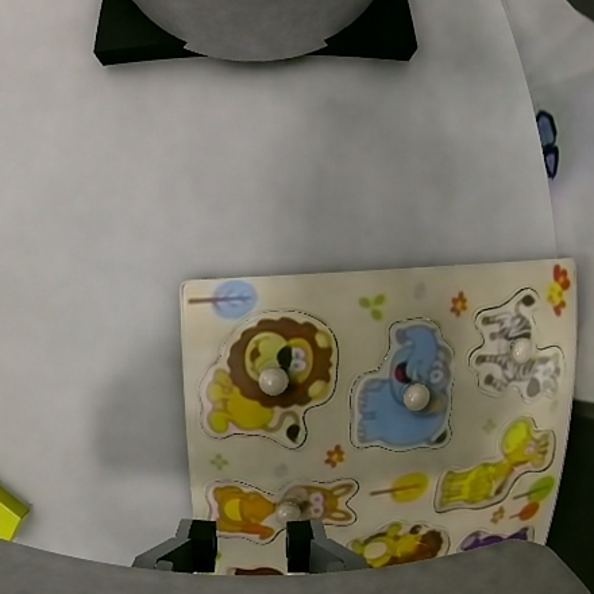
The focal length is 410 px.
To line the gripper up with the point at [339, 78], it should move 2 in to the right and 8 in up.
Between the wooden animal peg puzzle board near [462, 488] and the point at [34, 250], my fingertips are closest to the wooden animal peg puzzle board near [462, 488].
